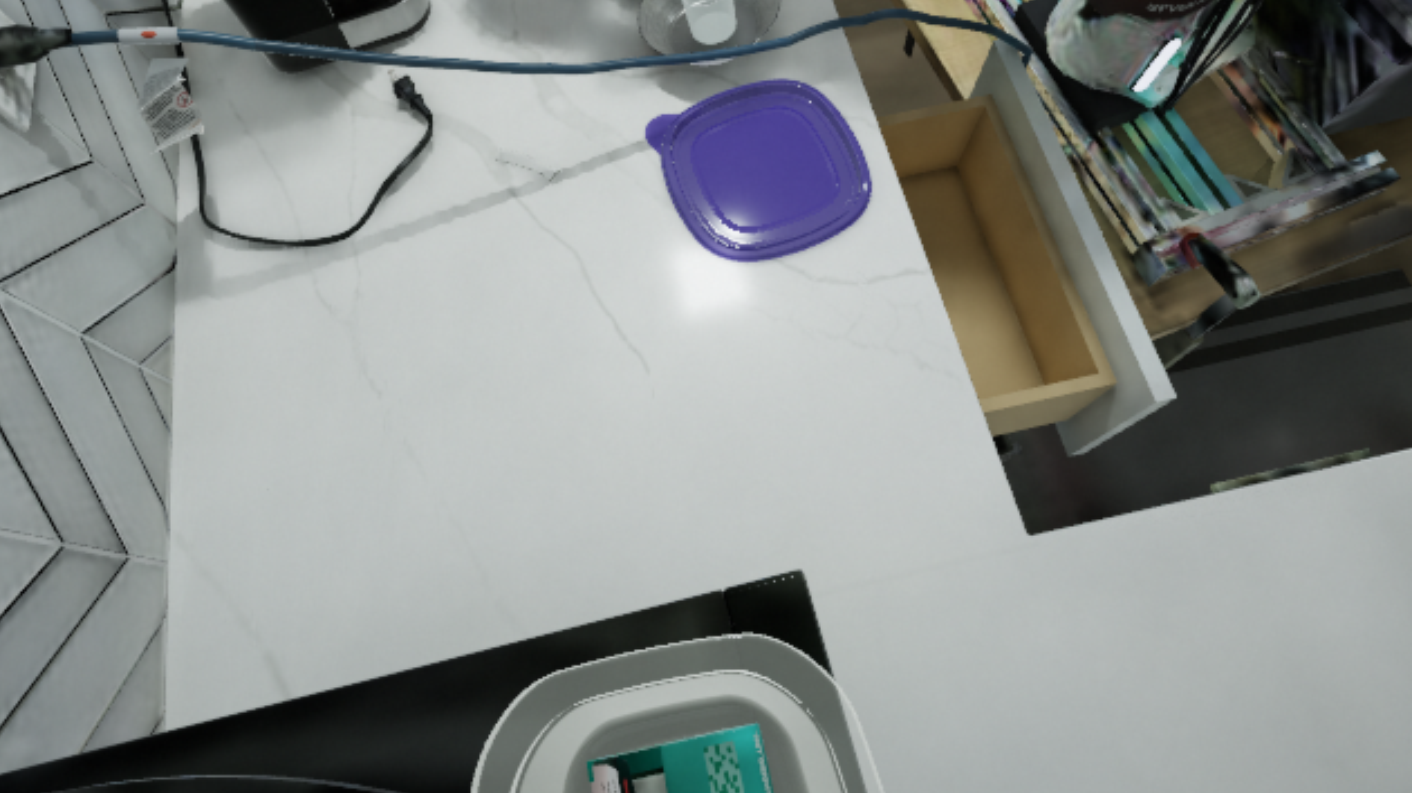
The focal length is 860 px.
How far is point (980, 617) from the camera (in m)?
0.613
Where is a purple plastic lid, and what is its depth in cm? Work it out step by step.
Location: (805, 171)
Edges: (674, 204), (853, 136)
Span in the image = sqrt((853 - 674)^2 + (204 - 136)^2) = 191 px
True span: about 17.1 cm
Distance = focal length * true span / span in the image = 860 * 17.1 / 191 = 77.0 cm
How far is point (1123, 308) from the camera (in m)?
0.744
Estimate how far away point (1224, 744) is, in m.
0.575
